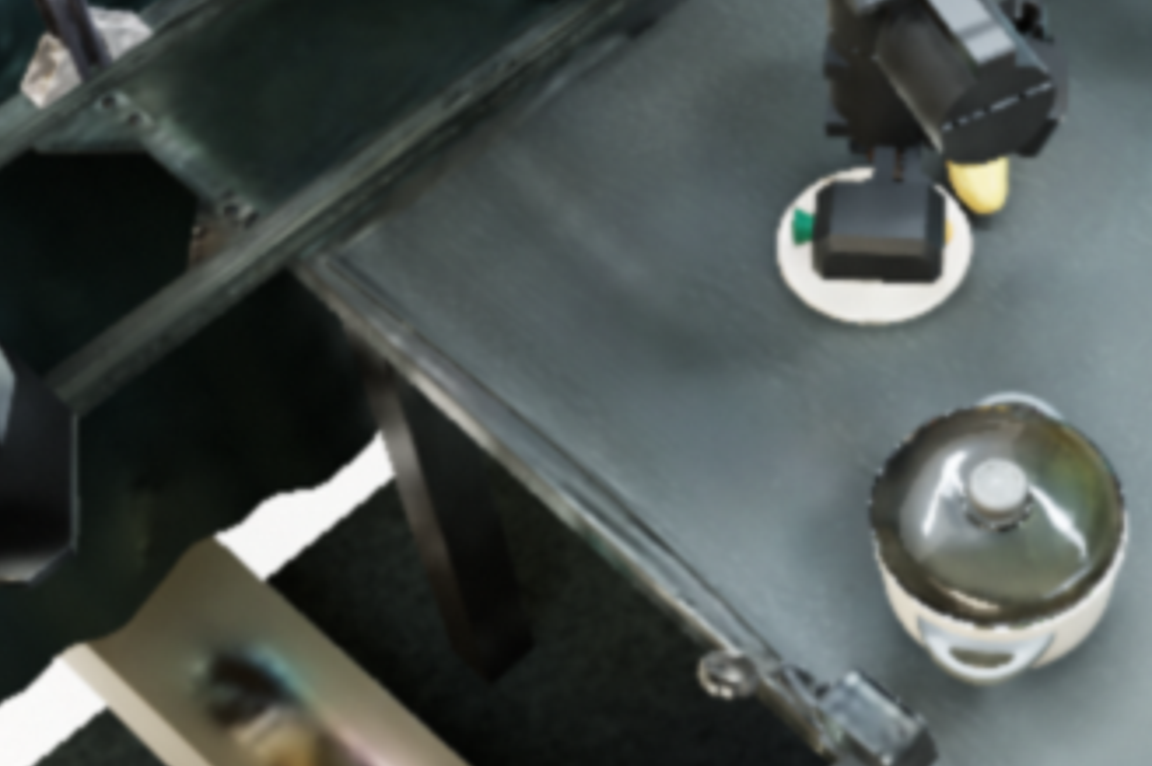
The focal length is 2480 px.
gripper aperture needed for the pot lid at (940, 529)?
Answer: 0.115 meters
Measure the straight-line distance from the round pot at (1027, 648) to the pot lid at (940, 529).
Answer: 0.065 meters
